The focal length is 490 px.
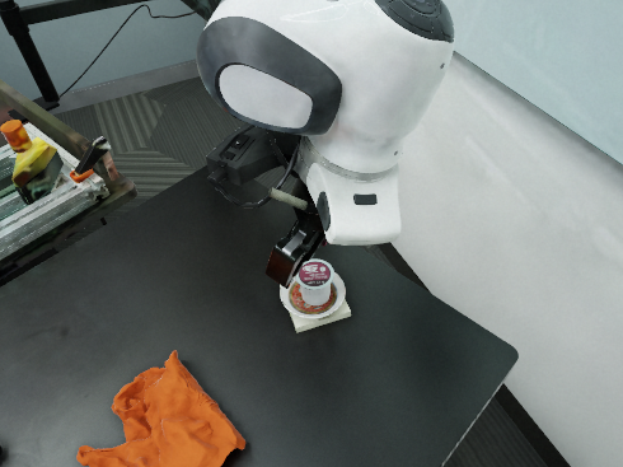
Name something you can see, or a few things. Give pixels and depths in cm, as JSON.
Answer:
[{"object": "coffee pod", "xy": [318, 280], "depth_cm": 61.5}, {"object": "orange cloth", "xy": [162, 446], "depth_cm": 52.9}]

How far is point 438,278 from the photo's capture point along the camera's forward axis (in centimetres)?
146.4

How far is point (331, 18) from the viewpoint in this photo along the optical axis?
1.037ft

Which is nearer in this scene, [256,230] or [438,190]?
[256,230]

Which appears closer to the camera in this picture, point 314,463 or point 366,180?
point 366,180

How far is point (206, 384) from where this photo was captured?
1.937 ft

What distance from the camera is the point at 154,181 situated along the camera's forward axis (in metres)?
2.15

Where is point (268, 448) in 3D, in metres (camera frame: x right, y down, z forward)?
(-0.047, 0.237, 0.536)

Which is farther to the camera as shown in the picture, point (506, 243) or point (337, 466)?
point (506, 243)

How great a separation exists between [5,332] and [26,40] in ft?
2.15

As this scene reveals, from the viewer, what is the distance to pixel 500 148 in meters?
1.01

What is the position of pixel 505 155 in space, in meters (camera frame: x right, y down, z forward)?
(0.402, -0.161, 1.004)

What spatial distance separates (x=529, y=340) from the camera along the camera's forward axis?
3.767 feet

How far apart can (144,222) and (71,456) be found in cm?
36.4

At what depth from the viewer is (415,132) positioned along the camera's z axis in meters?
1.30

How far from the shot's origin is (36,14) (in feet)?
3.21

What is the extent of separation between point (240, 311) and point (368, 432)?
0.23 m

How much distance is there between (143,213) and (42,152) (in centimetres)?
20.0
